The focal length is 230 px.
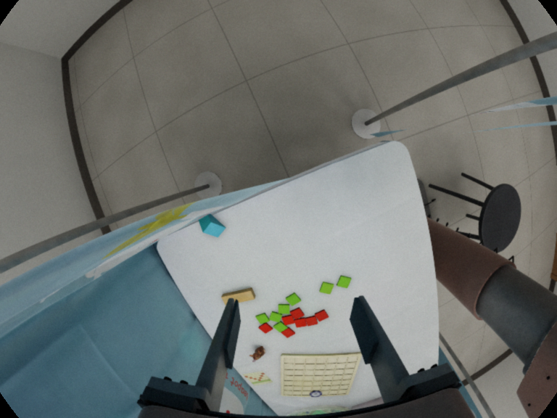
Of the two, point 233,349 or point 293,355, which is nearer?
point 233,349

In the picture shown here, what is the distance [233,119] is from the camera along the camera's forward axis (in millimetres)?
1126

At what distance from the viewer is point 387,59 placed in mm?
983

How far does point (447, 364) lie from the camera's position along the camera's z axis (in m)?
0.070

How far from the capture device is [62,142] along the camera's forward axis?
3.422 feet

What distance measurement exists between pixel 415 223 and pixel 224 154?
991mm

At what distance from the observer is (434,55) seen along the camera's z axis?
36.89 inches

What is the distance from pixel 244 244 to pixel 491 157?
5.329ft

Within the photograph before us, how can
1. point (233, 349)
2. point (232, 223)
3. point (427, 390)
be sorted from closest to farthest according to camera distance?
point (427, 390)
point (233, 349)
point (232, 223)

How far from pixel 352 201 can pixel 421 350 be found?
52.4cm

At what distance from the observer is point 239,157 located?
3.826 ft

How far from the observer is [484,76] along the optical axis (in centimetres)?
90.8

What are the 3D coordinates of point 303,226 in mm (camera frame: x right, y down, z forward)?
(49, 34, 451)

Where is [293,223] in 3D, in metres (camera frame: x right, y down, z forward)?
(0.029, 0.028, 0.452)

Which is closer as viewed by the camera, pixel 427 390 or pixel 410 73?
pixel 427 390

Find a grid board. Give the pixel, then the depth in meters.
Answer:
(321,367), 0.526 meters

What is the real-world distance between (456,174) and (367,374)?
119.6cm

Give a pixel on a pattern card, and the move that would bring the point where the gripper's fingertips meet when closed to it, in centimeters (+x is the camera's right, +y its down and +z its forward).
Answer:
(262, 376), offset (-6.1, 43.0, 41.1)

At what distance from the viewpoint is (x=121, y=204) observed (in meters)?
1.283
